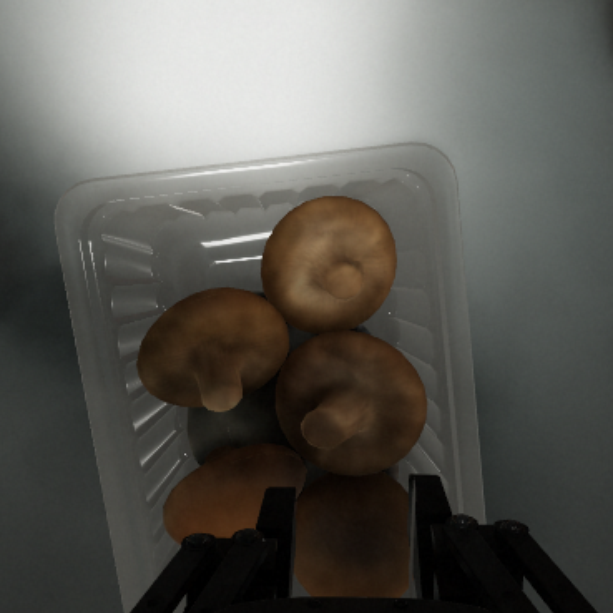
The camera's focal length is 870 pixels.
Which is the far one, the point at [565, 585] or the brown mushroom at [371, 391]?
brown mushroom at [371, 391]
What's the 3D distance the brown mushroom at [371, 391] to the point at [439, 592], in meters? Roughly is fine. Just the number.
0.12
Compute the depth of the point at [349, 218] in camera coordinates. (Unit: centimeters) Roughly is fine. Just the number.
27
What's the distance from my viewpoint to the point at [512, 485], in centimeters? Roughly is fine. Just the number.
32
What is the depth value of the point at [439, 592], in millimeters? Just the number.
165
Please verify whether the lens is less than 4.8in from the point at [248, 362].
no
